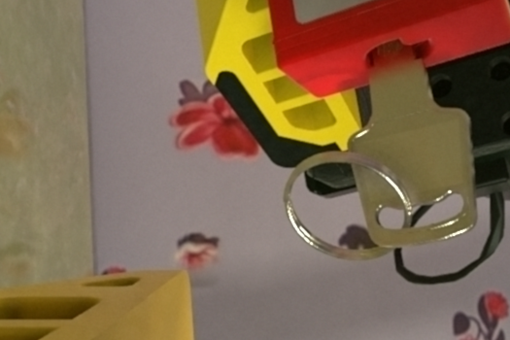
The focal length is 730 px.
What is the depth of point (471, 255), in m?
0.76
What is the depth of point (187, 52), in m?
0.76
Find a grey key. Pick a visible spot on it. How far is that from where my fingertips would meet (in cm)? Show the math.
Where the fingertips would meet: at (362, 313), depth ~ 9.5 cm
Grey key: at (390, 160), depth ~ 12.0 cm
Ahead = object depth - fingertip depth = 12.0 - 9.5 = 2.5 cm
Right of the fingertips ~ 0.7 cm
Down from the fingertips ~ -2.1 cm
Distance = sqrt(ahead**2 + right**2 + down**2) = sqrt(2.5**2 + 0.7**2 + (-2.1)**2) = 3.3 cm
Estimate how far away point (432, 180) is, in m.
0.12
